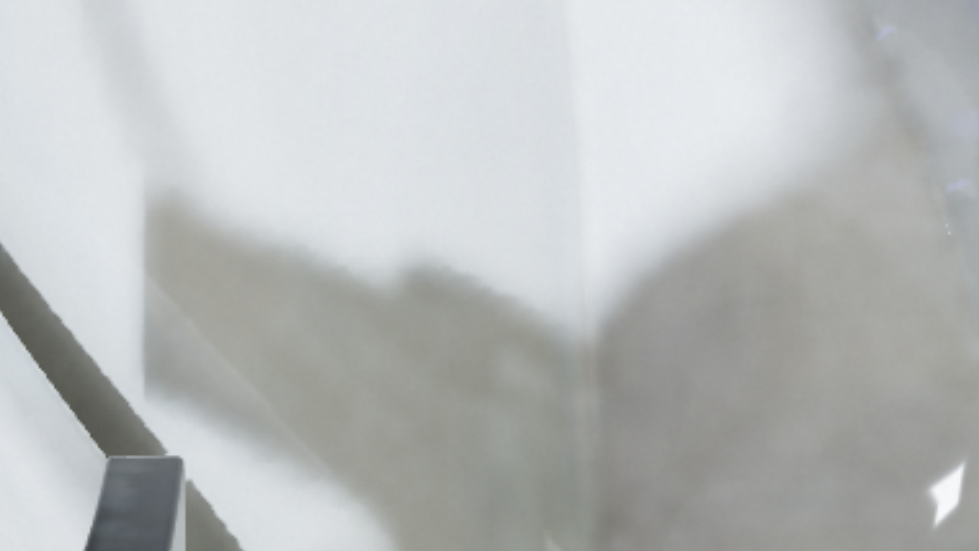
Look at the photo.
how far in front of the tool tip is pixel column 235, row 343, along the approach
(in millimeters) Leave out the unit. 44
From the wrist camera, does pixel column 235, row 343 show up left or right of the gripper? left
